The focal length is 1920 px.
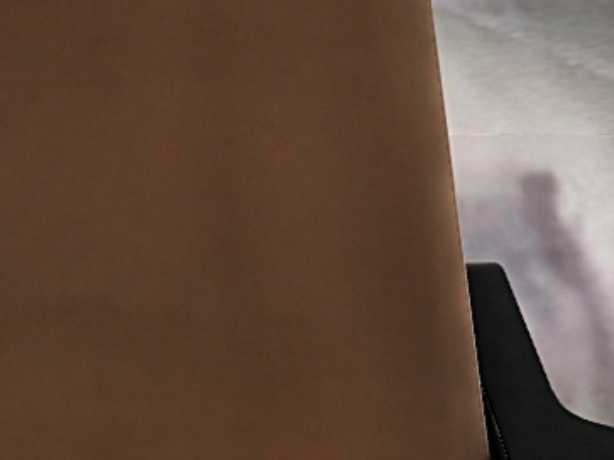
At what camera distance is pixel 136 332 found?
0.125 metres

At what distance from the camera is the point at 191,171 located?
0.431 ft

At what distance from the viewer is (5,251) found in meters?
0.127

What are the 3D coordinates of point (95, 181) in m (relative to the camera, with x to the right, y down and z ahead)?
(-0.014, -0.003, 0.130)

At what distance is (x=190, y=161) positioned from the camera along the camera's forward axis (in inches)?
5.19

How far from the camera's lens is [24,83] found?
0.438 feet

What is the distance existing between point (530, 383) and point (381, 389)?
0.47 inches

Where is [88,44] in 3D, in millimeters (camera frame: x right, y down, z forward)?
(-15, -13, 135)

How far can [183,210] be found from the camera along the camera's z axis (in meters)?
0.130

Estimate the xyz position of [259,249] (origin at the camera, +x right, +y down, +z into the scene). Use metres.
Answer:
(-0.003, 0.001, 0.129)

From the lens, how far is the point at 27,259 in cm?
12.7

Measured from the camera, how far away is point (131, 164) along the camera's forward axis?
131 mm

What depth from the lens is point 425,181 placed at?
0.436 ft

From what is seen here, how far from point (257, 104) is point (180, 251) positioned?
1.3 centimetres
